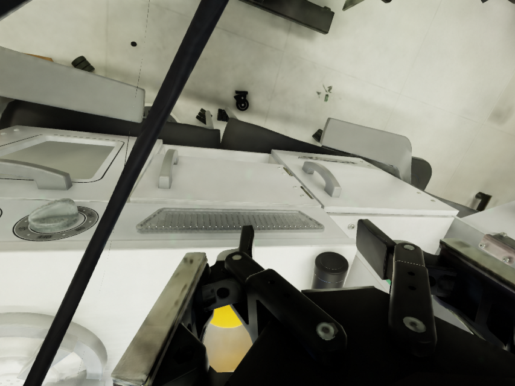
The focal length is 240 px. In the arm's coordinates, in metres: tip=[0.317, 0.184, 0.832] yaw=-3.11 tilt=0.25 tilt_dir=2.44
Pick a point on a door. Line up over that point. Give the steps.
Door: pixel (200, 175)
Going straight down, the gripper lands at: (219, 102)
Error right in the image: about -0.076 m
Error up in the image: about -0.036 m
Image right, in the arm's axes = (cos(yaw), sin(yaw)) = (cos(-3.11), sin(-3.11)) = (-1.000, -0.032)
Image up, in the arm's axes = (-sin(yaw), cos(yaw)) = (0.032, -1.000)
Move = error right * image right + error up * image up = -0.076 * (-1.000, -0.032) + (-0.036) * (0.032, -1.000) = (0.075, 0.038) m
Target = tip + move = (0.317, 0.184) + (0.075, 0.038) = (0.392, 0.222) m
Length of the move = sqrt(0.075^2 + 0.038^2) = 0.084 m
Lined up already (within 0.02 m)? 0.084 >= 0.02, so no
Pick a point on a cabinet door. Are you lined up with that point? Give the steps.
Cabinet door: pixel (365, 182)
Going straight down, the gripper lands at: (219, 102)
Error right in the image: about 0.225 m
Error up in the image: about -0.096 m
Image right, in the arm's axes = (cos(yaw), sin(yaw)) = (cos(-3.11), sin(-3.11)) = (-1.000, -0.032)
Image up, in the arm's axes = (-sin(yaw), cos(yaw)) = (0.032, -1.000)
Move = error right * image right + error up * image up = 0.225 * (-1.000, -0.032) + (-0.096) * (0.032, -1.000) = (-0.228, 0.089) m
Target = tip + move = (0.317, 0.184) + (-0.228, 0.089) = (0.089, 0.273) m
Length of the move = sqrt((-0.228)^2 + 0.089^2) = 0.245 m
Lined up (within 0.02 m)? 0.245 >= 0.02, so no
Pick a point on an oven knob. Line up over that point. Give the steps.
Oven knob: pixel (64, 216)
Going straight down, the gripper lands at: (219, 102)
Error right in the image: about -0.189 m
Error up in the image: about -0.008 m
Image right, in the arm's axes = (cos(yaw), sin(yaw)) = (cos(-3.11), sin(-3.11)) = (-1.000, -0.032)
Image up, in the arm's axes = (-sin(yaw), cos(yaw)) = (0.032, -1.000)
Move = error right * image right + error up * image up = -0.189 * (-1.000, -0.032) + (-0.008) * (0.032, -1.000) = (0.189, 0.014) m
Target = tip + move = (0.317, 0.184) + (0.189, 0.014) = (0.506, 0.198) m
Length of the move = sqrt(0.189^2 + 0.014^2) = 0.190 m
Lined up already (within 0.02 m)? 0.190 >= 0.02, so no
